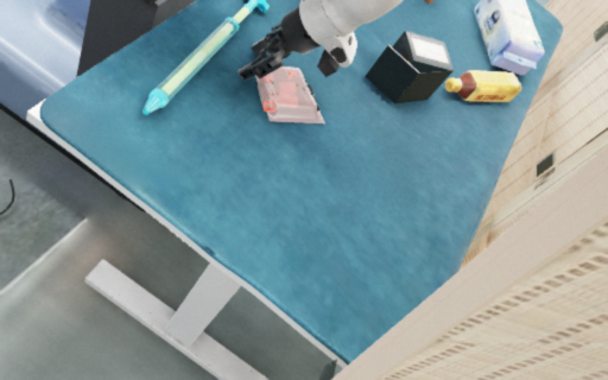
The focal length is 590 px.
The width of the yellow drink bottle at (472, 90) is 6.6cm.
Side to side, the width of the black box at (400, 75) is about 16.3cm.
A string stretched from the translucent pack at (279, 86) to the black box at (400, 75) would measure 26.2cm.
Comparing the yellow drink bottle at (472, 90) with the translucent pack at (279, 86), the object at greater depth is the yellow drink bottle.
